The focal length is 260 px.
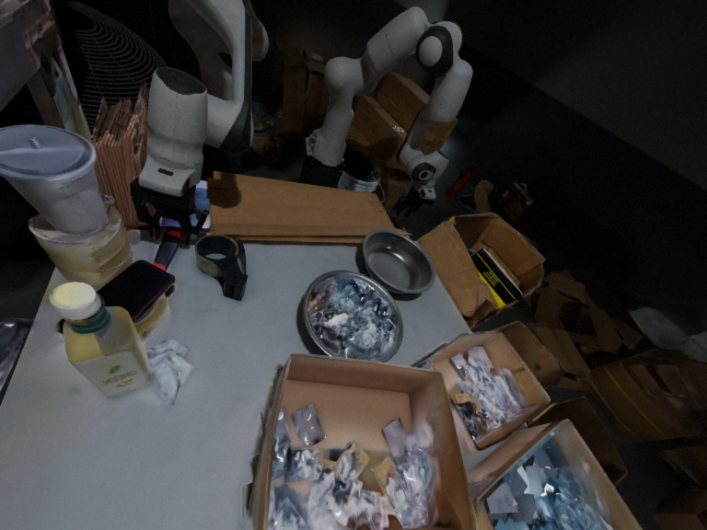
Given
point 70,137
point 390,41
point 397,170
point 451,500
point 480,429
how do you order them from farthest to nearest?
point 397,170 → point 390,41 → point 480,429 → point 451,500 → point 70,137

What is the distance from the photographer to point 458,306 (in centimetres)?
88.6

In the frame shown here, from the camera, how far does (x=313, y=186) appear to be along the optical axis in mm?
1060

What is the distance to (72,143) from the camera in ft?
1.216

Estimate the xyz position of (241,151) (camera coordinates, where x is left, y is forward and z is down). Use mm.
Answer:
(249, 579, -253)

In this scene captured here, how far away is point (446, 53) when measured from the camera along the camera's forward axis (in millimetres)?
736

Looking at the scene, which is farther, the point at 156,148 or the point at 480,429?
the point at 480,429

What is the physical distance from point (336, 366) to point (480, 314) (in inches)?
22.81

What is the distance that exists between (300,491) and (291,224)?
26.50 inches

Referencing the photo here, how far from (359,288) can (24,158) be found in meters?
0.598

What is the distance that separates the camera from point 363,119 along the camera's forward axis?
1.760 m

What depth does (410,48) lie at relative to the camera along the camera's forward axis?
0.815m

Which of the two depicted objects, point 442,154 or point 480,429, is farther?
point 442,154

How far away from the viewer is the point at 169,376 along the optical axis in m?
0.446

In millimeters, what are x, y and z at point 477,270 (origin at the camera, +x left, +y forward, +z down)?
(-422, 887, 20)

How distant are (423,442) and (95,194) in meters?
0.731

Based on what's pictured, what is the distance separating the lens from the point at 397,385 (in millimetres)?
581
